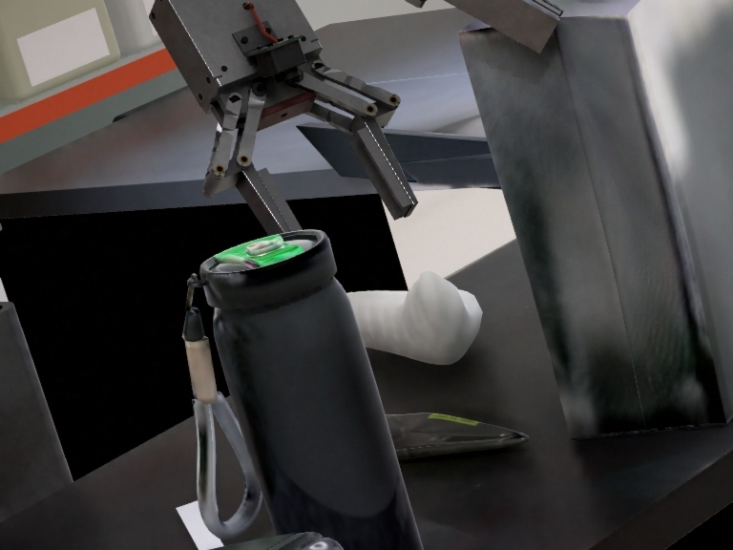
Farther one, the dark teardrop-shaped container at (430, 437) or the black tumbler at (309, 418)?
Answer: the dark teardrop-shaped container
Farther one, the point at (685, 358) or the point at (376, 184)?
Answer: the point at (376, 184)
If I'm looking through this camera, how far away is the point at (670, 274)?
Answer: approximately 1.53 m
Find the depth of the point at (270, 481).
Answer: approximately 1.41 m
